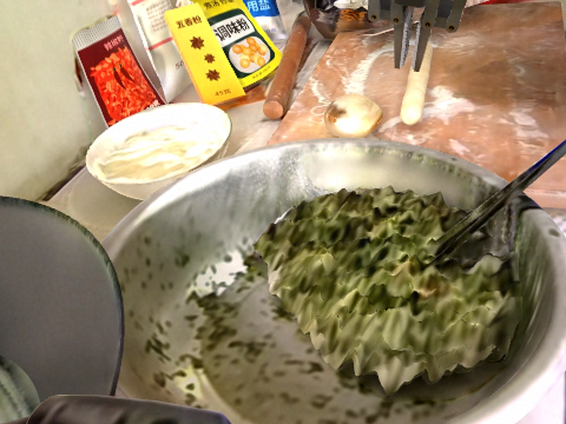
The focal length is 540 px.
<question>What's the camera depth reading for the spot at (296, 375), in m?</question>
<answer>It's 0.408m away.</answer>
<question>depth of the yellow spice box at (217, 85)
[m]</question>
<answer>That's 0.778m.</answer>
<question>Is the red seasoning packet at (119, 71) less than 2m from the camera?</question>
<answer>Yes</answer>
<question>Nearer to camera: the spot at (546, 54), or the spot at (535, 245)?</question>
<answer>The spot at (535, 245).</answer>
